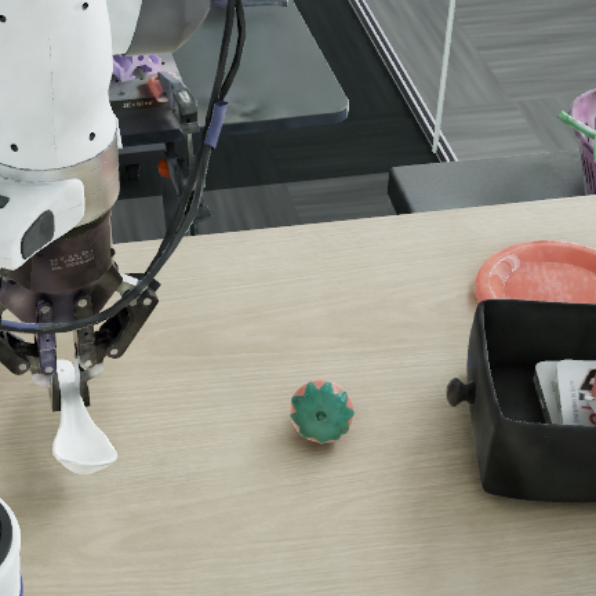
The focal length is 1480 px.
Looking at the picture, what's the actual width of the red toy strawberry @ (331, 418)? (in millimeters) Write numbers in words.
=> forty-five millimetres
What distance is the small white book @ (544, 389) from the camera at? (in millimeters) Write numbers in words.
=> one thousand sixty-nine millimetres
